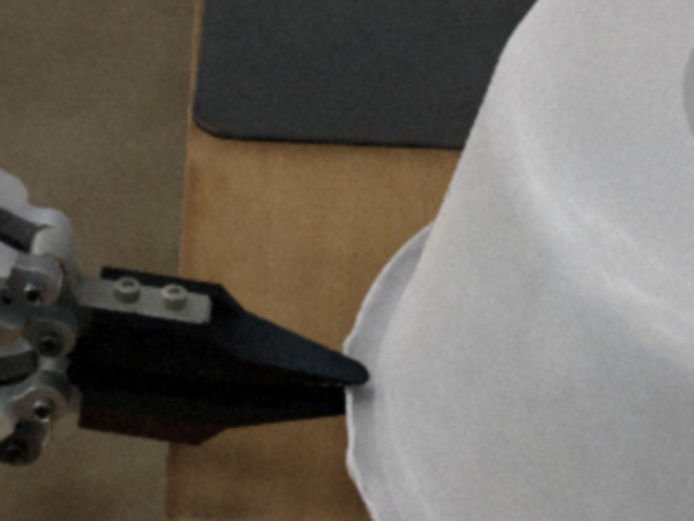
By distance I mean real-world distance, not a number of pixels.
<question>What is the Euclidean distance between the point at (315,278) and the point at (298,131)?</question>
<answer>About 6 cm</answer>
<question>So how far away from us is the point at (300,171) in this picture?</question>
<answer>About 138 cm</answer>
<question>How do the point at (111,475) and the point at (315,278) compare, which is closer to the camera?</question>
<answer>The point at (315,278)</answer>
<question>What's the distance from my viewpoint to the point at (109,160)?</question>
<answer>About 268 cm</answer>
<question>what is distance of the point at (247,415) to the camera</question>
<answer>About 125 cm</answer>
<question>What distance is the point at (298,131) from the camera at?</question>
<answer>About 139 cm</answer>
